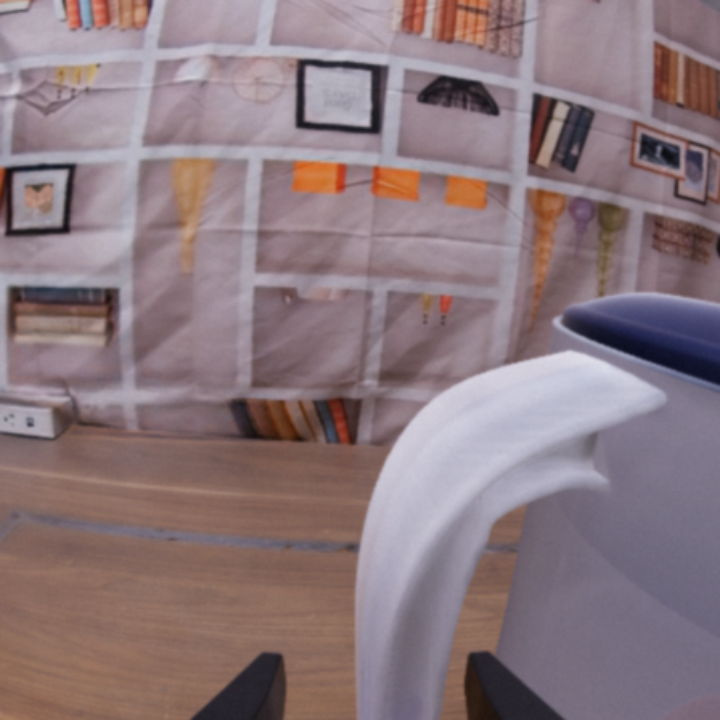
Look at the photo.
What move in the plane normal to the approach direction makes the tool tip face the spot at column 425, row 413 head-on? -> 0.009 metres to the right, 0.050 metres up
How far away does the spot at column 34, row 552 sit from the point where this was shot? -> 0.387 metres
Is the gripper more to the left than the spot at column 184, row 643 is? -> nope
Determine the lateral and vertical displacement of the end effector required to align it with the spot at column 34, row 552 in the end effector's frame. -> 0.315 metres to the left, 0.150 metres down
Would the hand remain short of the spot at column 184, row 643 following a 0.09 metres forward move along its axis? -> yep
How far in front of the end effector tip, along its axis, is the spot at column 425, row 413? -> 0.014 metres
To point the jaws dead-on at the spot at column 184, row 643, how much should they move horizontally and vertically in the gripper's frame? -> 0.137 metres to the left, 0.170 metres down
